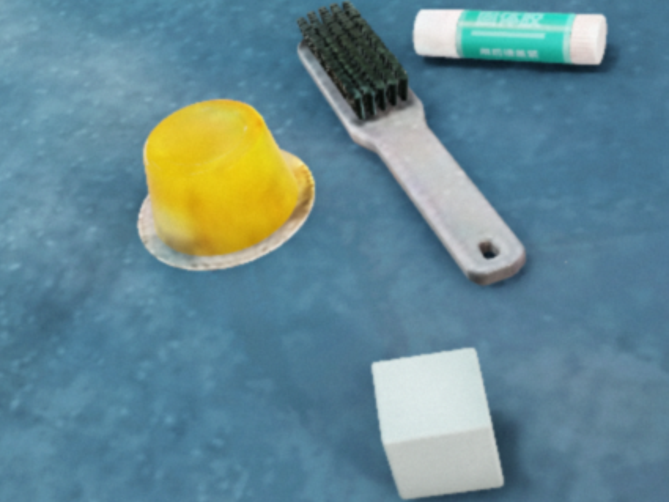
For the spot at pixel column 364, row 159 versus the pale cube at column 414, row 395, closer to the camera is the pale cube at column 414, row 395.
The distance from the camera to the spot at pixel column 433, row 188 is 50.1cm.
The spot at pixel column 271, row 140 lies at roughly 50.9cm from the camera.
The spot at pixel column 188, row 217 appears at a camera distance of 49.8cm.
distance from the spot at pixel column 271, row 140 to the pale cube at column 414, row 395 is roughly 17.0cm
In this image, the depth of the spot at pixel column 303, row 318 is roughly 47.0cm.
